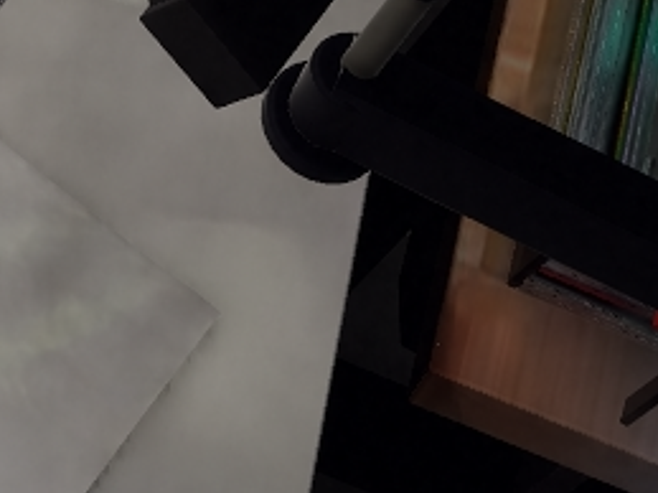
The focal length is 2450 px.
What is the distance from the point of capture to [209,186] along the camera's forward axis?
3.078 ft

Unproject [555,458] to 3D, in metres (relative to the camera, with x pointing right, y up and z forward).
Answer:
(0.102, -0.096, 1.112)

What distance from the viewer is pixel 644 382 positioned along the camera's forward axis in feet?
3.647

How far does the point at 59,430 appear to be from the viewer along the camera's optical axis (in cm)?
86.5

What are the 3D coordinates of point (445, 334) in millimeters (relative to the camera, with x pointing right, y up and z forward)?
(51, -38, 1080)

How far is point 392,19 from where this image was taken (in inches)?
21.68

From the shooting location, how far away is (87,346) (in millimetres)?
884

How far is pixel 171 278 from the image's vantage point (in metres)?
0.911

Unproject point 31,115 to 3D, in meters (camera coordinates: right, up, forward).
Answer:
(-0.112, 0.049, 0.919)

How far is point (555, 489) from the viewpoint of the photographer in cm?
114.3

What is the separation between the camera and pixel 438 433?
1.791 m

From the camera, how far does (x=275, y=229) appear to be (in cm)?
94.2
